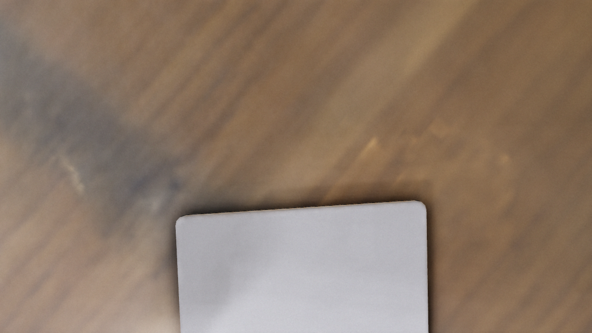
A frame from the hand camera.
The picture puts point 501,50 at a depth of 13.2 centimetres.
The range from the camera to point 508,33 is 13.2 centimetres.
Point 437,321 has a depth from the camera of 13.1 centimetres.
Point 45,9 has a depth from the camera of 13.3 centimetres.
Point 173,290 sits 13.1 centimetres from the camera.
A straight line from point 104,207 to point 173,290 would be 2.4 centimetres long.
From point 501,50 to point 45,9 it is 10.5 centimetres.
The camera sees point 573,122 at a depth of 13.2 centimetres.
